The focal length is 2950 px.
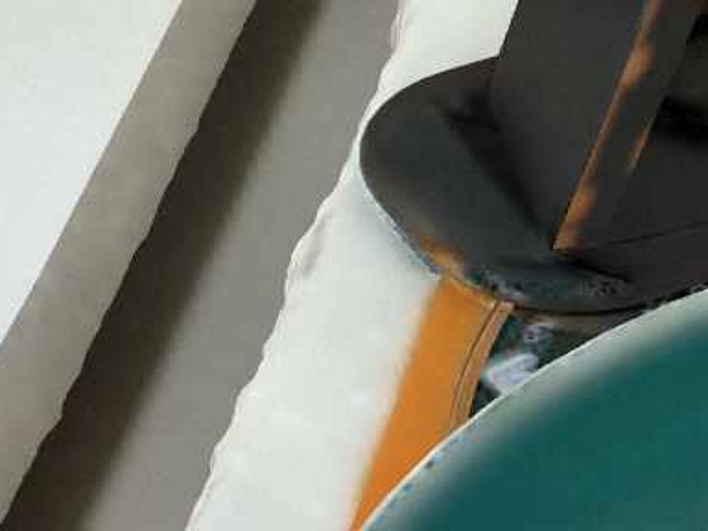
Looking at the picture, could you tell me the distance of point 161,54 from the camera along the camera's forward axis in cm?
54.5

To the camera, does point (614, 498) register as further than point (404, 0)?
No

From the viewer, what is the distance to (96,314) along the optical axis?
0.53 metres

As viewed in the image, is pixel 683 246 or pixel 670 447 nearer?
pixel 670 447

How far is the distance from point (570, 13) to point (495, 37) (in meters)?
0.06

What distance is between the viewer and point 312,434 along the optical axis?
434 mm

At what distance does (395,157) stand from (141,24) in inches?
3.67

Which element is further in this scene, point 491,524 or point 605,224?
point 605,224

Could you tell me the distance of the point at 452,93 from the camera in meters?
0.48

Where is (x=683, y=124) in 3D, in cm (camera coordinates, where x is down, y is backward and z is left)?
(-2.3, -47.5, -5.3)

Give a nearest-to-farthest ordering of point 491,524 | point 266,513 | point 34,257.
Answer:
point 491,524, point 266,513, point 34,257

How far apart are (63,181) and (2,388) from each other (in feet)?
0.14

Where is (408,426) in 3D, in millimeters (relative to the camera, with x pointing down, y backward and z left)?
(24, -430, -8)

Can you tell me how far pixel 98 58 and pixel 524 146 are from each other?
107 millimetres

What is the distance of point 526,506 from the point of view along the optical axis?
299 millimetres

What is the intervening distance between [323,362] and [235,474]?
0.03 metres

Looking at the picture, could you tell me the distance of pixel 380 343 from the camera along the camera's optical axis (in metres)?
0.45

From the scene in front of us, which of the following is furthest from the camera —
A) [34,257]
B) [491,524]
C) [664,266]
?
[34,257]

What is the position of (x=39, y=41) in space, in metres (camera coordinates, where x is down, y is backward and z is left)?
(-0.042, -0.546, 0.058)

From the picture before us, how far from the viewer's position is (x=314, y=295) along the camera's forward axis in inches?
18.03

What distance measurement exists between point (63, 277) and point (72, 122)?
0.106 feet

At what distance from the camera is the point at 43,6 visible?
21.82 inches

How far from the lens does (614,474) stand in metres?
0.31
